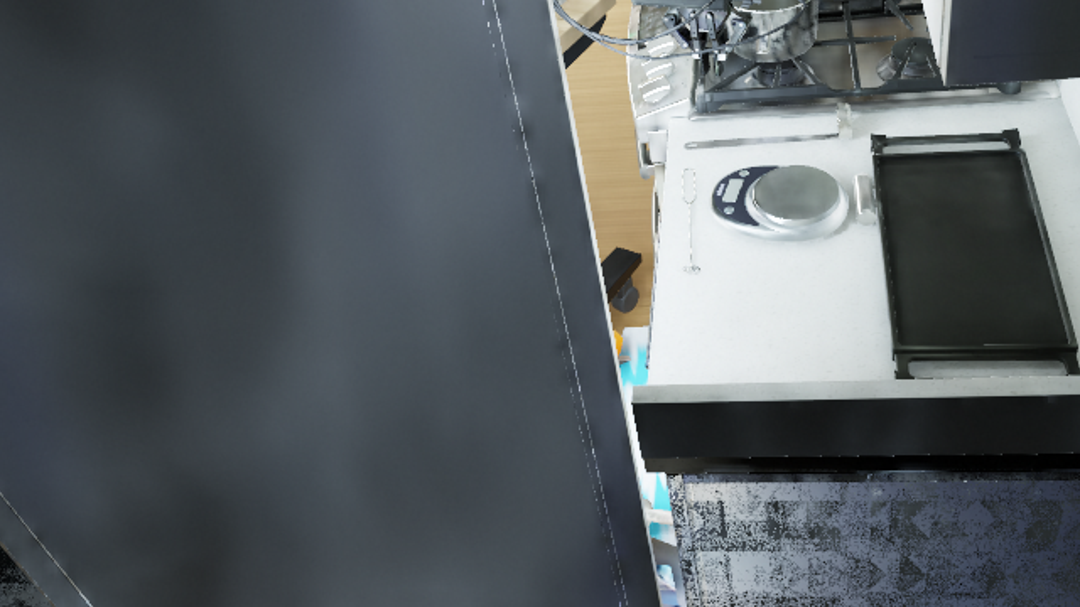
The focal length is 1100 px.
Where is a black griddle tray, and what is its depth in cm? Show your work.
Position in the image: (971, 285)
Endpoints: (882, 265), (1050, 246)
Apparent span = sqrt((1050 - 882)^2 + (265 - 246)^2) = 169 px
Actual span ≈ 22.1 cm
Distance from the camera = focal length * actual span / apparent span = 1100 * 22.1 / 169 = 143.8 cm
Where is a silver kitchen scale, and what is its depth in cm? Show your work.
Position in the image: (795, 188)
Endpoints: (709, 204), (848, 204)
Apparent span = 848 - 709 = 139 px
Actual span ≈ 20.2 cm
Distance from the camera = focal length * actual span / apparent span = 1100 * 20.2 / 139 = 159.9 cm
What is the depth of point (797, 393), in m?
1.239
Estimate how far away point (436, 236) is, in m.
1.124
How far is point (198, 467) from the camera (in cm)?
143.1
